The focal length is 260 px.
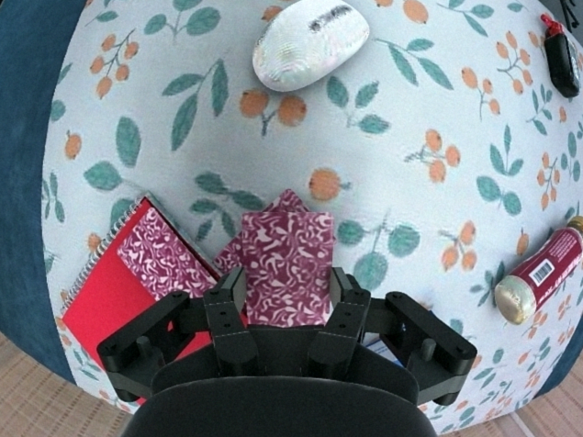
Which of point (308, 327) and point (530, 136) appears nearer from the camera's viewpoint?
point (308, 327)

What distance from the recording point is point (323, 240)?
0.158 metres

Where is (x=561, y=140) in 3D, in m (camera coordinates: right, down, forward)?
(0.346, -0.101, 0.183)

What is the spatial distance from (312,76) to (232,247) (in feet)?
0.459

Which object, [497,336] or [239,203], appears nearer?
[239,203]

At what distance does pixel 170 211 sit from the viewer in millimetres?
191

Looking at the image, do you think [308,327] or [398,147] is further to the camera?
[398,147]

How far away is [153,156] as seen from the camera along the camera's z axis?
183mm

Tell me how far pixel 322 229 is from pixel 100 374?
34.6 cm

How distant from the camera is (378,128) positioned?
0.182 meters

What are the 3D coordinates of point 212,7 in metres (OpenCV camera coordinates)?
(-0.068, -0.181, 0.159)

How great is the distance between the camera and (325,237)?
0.158m

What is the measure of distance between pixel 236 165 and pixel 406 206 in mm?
139

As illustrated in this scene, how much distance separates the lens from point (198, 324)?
0.113 metres

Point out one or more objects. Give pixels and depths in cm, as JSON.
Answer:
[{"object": "white computer mouse", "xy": [279, 52], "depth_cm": 14.6}]

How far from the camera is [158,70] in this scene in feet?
0.553

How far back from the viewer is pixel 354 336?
0.076 metres

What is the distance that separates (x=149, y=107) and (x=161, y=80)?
0.025 metres
